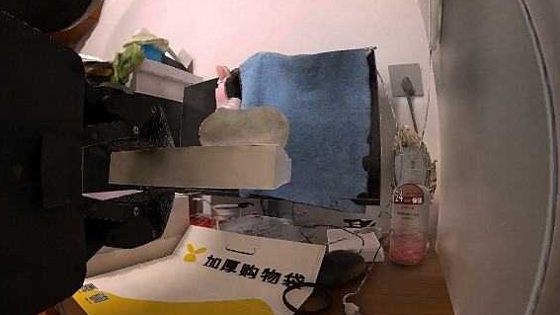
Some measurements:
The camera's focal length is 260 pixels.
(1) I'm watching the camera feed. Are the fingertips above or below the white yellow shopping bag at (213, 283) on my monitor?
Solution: Above.
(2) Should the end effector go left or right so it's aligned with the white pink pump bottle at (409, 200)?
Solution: Right.
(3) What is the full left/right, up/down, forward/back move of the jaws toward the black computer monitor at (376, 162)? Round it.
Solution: 28 cm right; 2 cm up; 32 cm forward.
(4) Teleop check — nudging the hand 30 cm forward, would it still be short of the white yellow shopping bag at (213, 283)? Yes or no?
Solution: No.
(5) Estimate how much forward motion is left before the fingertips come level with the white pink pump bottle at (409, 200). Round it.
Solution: Approx. 20 cm.
